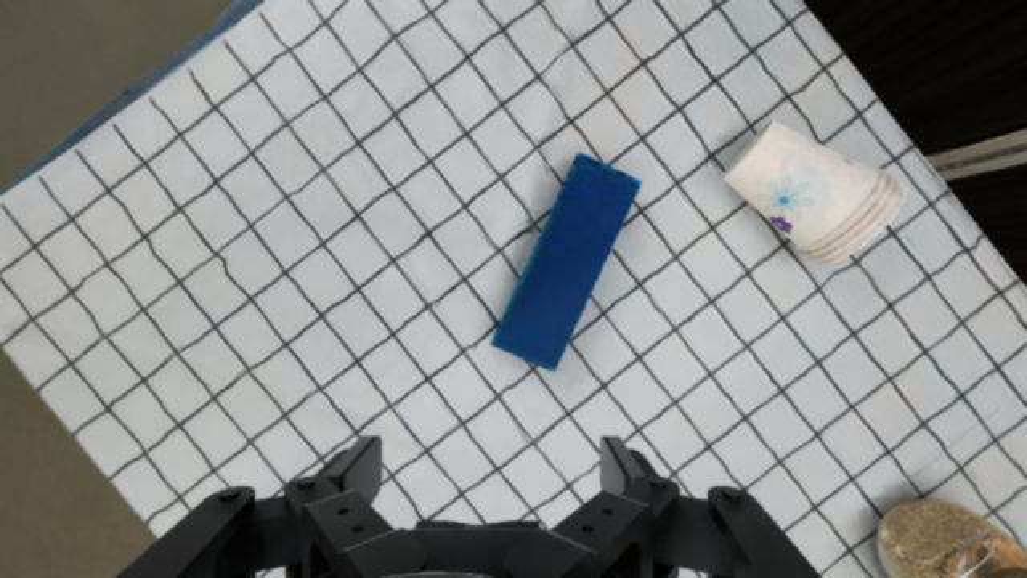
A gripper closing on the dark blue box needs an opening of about 52 millimetres.
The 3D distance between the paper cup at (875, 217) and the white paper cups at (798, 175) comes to 54 millimetres.
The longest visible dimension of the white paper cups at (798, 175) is 98 millimetres.
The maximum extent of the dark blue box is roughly 156 millimetres.
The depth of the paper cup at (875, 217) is 282 millimetres.
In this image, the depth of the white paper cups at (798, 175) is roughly 296 millimetres.
